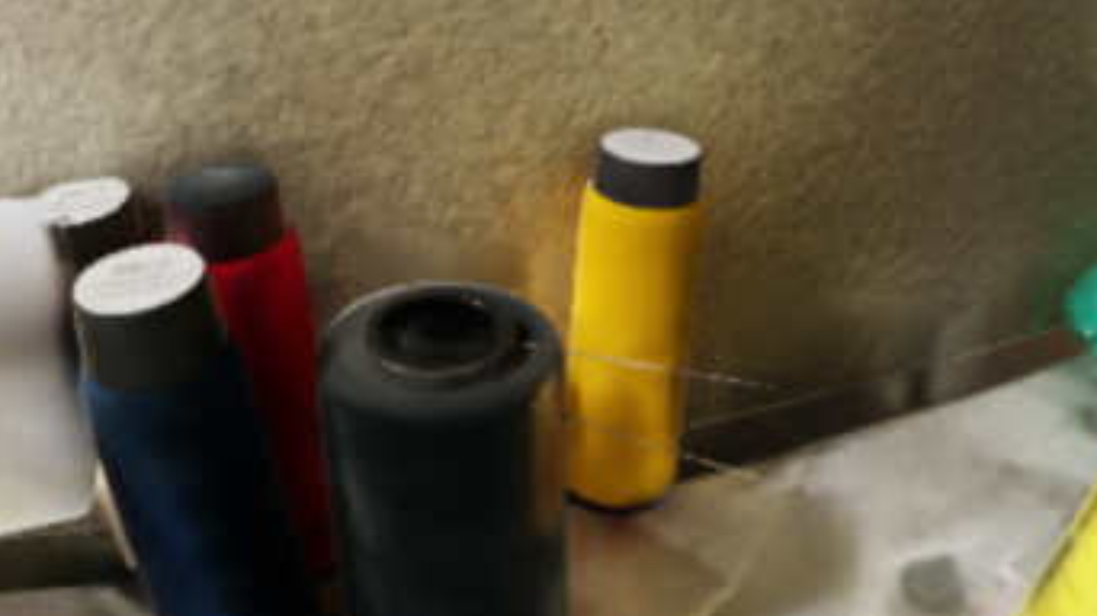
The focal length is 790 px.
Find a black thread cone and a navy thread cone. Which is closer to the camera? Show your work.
Black thread cone: pixel (482, 569), depth ~ 17.3 cm
Navy thread cone: pixel (187, 370), depth ~ 14.5 cm
Comparison: 14.5 < 17.3
Closer to the camera: navy thread cone
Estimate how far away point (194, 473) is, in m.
0.150
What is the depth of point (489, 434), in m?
0.157
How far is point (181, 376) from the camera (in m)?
0.144
